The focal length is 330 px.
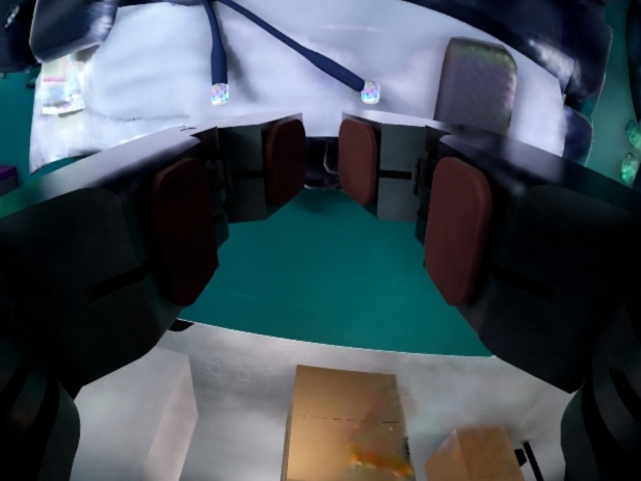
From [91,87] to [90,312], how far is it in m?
0.21

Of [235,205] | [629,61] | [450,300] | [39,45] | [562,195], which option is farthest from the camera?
[629,61]

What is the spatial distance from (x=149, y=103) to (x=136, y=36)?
1.71 inches

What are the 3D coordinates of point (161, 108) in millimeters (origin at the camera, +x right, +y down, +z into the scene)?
(-98, -81, 177)

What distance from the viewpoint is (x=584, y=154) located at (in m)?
0.21

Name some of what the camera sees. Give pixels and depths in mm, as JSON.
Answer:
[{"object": "dark blue cable", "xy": [218, 92], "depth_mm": 148}]

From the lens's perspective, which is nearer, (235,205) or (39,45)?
(235,205)

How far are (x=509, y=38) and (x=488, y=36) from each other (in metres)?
0.02

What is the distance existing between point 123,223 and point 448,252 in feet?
0.20

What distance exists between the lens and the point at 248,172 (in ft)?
0.37

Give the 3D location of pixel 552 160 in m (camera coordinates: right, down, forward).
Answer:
(0.048, -0.017, 0.056)

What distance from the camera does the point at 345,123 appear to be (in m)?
0.12

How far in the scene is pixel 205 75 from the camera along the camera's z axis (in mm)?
165

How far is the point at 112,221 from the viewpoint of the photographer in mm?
47

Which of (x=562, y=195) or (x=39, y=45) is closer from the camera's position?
(x=562, y=195)

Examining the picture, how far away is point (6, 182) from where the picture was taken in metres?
0.32

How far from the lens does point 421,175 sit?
9.6 cm

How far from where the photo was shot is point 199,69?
16.2cm
